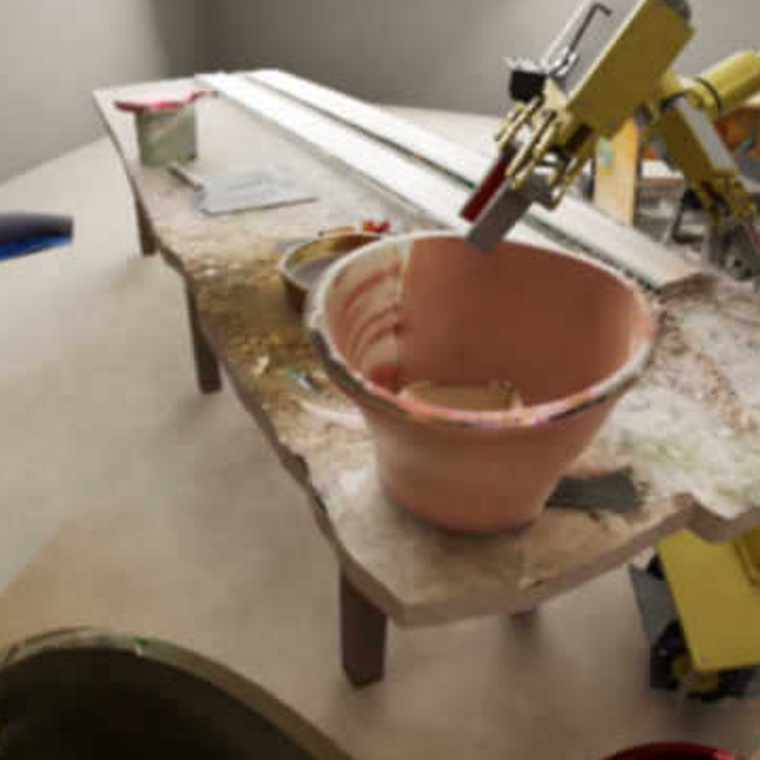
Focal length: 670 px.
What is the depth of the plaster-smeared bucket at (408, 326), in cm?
60.0
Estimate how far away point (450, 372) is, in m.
0.645
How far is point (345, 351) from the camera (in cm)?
53.8
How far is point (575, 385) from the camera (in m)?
0.570
